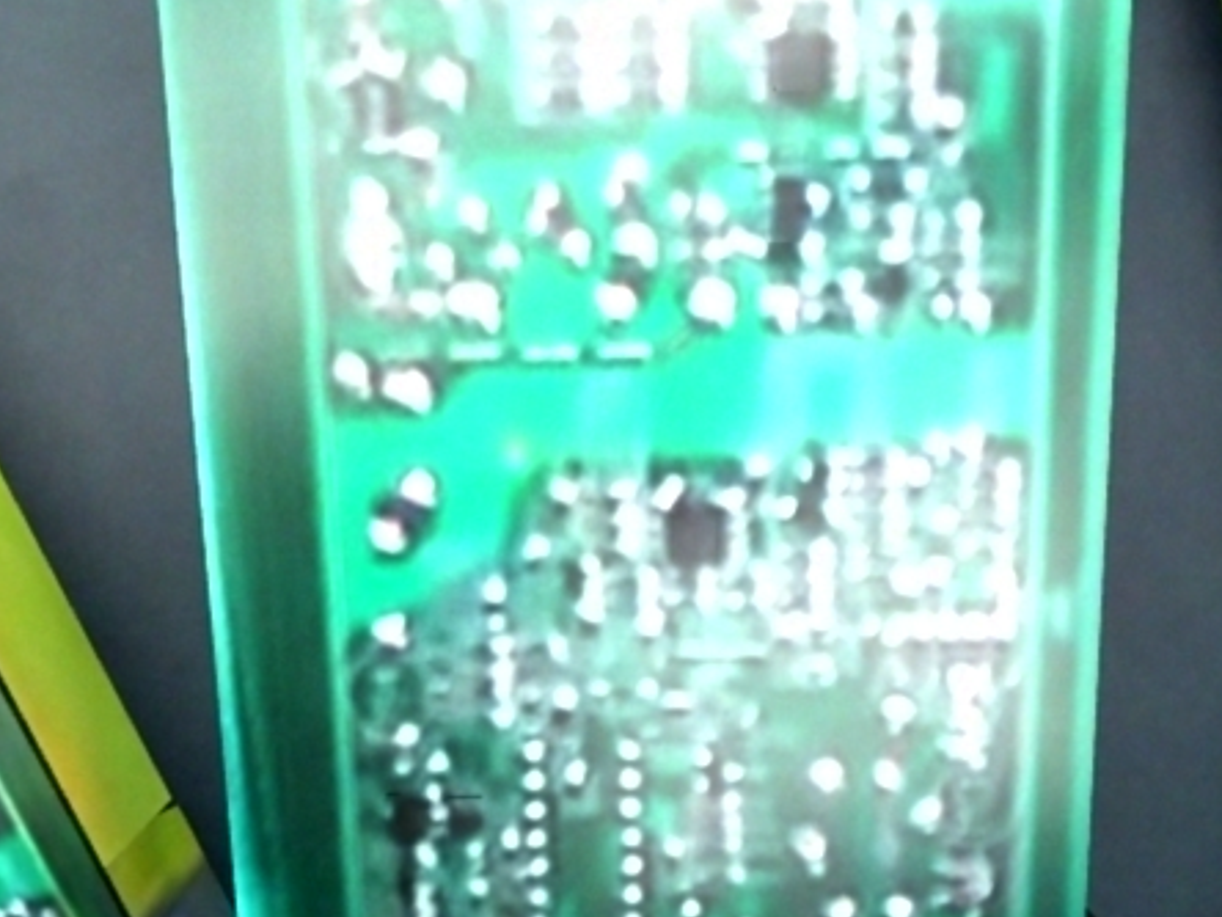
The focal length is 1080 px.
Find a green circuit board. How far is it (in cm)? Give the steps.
Location: (810, 320)
Edge pixels: (198, 465), (1106, 465)
Size in the image = 1106 - 198 = 908 px
Actual size ~ 8.3 cm
Distance = focal length * actual size / size in the image = 1080 * 8.3 / 908 = 9.9 cm
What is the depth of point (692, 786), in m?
0.10
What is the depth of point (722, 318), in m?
0.10
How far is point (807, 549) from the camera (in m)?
0.10
